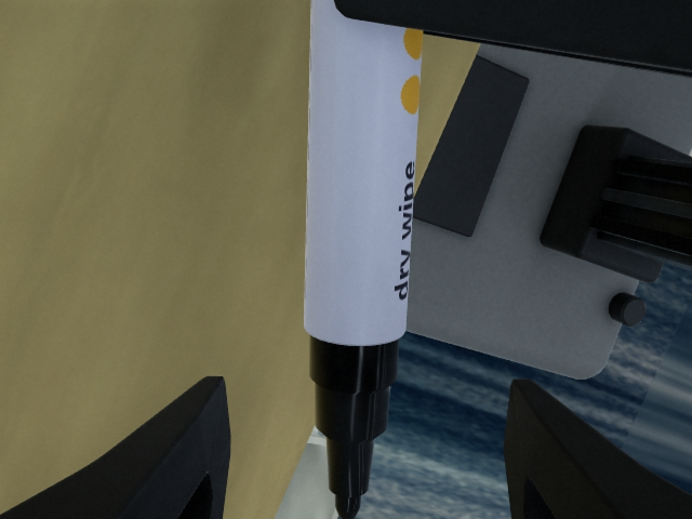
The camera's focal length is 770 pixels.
### What's the distance from my viewpoint to the white marker near (342, 250)? Answer in a sentence.
Its depth is about 0.114 m.

### What's the distance from my viewpoint to point (524, 140)? Answer in a sentence.
Its depth is about 0.921 m.

### What's the distance from my viewpoint to point (604, 171)? Answer in a sentence.
Its depth is about 0.876 m.

### What's the distance from my viewpoint to point (508, 190)? Answer in a sentence.
Its depth is about 0.928 m.

### What's the distance from my viewpoint to point (463, 93)? Answer in a sentence.
Its depth is about 0.874 m.

